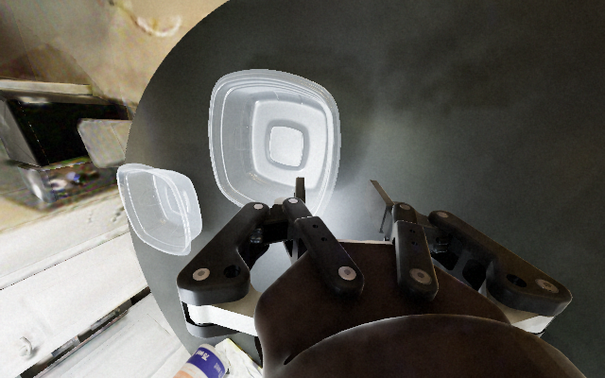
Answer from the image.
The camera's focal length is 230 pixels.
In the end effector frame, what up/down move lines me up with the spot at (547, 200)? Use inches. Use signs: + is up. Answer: -1.3
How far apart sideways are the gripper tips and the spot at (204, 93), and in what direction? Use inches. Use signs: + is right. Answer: -6.7
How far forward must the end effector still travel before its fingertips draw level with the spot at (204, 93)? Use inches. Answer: 8.8
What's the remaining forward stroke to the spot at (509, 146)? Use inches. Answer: 2.2
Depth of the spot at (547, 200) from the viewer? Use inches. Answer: 8.8
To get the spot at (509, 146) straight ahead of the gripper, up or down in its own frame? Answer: up
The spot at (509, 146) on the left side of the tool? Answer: No
